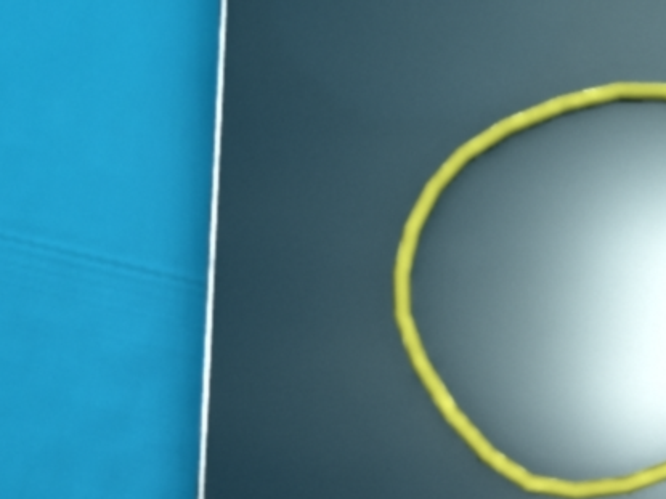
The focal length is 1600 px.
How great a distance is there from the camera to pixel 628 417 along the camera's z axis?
0.564 feet

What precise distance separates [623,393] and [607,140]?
0.029 metres

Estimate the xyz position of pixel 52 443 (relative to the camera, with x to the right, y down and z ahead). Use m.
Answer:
(-0.034, 0.024, 0.197)

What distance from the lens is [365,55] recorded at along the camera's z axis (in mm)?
186

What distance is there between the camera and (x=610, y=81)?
0.181m

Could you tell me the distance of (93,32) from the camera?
0.686 feet

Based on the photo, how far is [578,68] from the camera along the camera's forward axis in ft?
0.598

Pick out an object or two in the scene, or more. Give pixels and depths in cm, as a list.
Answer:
- yellow rubber band [442,180]: 18.0 cm

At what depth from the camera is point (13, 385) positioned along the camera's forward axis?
0.200 meters

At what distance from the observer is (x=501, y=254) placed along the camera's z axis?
0.178 m

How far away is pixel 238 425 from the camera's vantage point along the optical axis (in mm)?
178

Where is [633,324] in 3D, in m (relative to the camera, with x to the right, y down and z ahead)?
(0.033, 0.008, 0.174)
